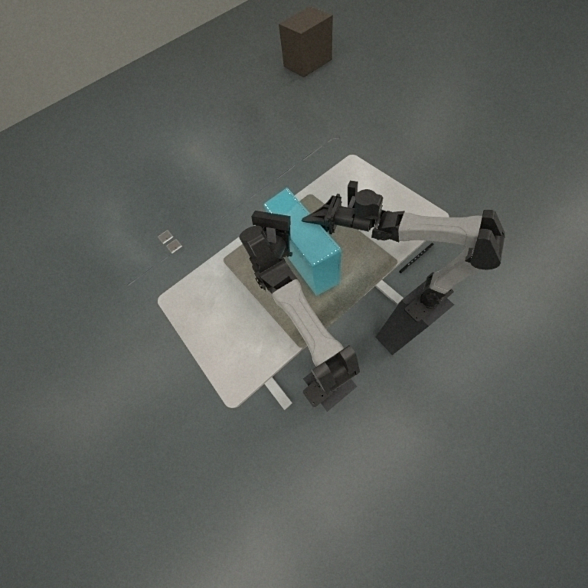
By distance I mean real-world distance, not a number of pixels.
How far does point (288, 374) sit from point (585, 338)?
1.690 meters

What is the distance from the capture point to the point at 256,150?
2.392 metres

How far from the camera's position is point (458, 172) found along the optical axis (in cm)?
202.8

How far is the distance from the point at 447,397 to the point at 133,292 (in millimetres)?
2160

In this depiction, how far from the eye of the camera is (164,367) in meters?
1.656

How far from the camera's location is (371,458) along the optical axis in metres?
1.340

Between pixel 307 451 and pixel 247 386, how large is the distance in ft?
2.570

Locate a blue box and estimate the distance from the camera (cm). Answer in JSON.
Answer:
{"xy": [318, 273], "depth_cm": 80.1}

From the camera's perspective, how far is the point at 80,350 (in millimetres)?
1772

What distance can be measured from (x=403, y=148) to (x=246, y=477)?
8.653 feet

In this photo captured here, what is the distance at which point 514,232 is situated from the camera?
5.800 ft

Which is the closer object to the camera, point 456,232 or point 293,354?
point 456,232

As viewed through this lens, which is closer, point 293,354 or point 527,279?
point 293,354

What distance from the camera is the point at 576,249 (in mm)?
1671

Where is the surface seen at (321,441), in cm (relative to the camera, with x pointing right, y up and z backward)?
(15.1, -79.4, -139.5)

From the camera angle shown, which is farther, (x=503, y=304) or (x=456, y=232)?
(x=503, y=304)

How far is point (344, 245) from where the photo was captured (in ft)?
3.384

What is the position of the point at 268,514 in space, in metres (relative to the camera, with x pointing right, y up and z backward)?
(-0.128, -1.100, -1.294)
